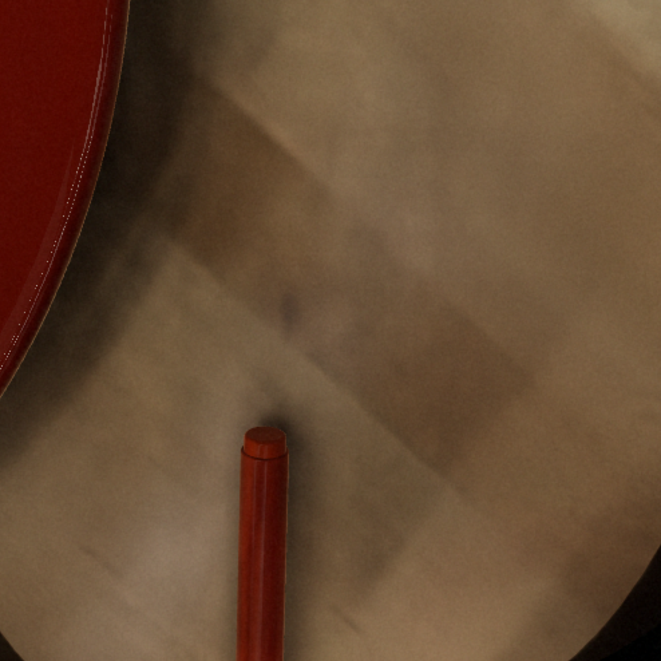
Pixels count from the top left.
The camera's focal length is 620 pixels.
<question>The point at (328, 127) and the point at (206, 391): distance?
(a) 2.8 centimeters (b) 5.4 centimeters (c) 0.7 centimeters (d) 1.4 centimeters</question>
<answer>b</answer>
<question>The point at (167, 118) and the point at (74, 474): distance?
(a) 3.4 centimeters (b) 1.7 centimeters (c) 7.0 centimeters</question>
<answer>c</answer>
<question>The point at (614, 426) and the point at (431, 356): distance?
(a) 17.4 centimeters (b) 37.1 centimeters (c) 8.2 centimeters (d) 3.8 centimeters</question>
<answer>d</answer>
<question>Give me the depth of the point at (206, 391).
(a) 11.8 centimeters (b) 5.7 centimeters (c) 2.7 centimeters (d) 24.5 centimeters</question>
<answer>a</answer>
<question>I'd like the distance from the camera to the point at (167, 118).
(a) 10.4 centimeters (b) 5.9 centimeters</question>
<answer>a</answer>
<question>Find the distance between the point at (328, 127) and the camera.
(a) 10.8 centimeters (b) 16.6 centimeters (c) 7.0 centimeters</question>
<answer>a</answer>
<question>Could you estimate how far the point at (74, 474) is from the camera?
(a) 17.8 centimeters (b) 11.9 centimeters</question>
<answer>b</answer>
